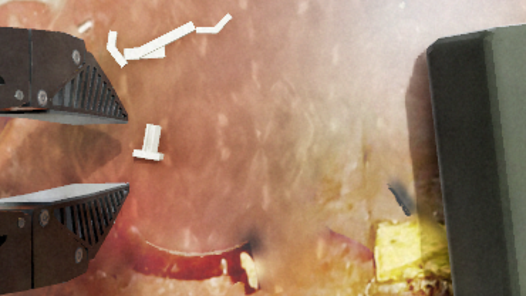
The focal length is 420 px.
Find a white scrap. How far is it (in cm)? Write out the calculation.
Position in the image: (181, 30)
Edge pixels: (137, 54), (194, 25)
Apparent span = sqrt((194 - 137)^2 + (54 - 25)^2) = 64 px
Actual span ≈ 3.5 cm
Distance from the camera = focal length * actual span / apparent span = 420 * 3.5 / 64 = 23.0 cm
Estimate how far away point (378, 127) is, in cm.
23.6
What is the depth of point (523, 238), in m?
0.177
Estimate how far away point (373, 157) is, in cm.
23.6
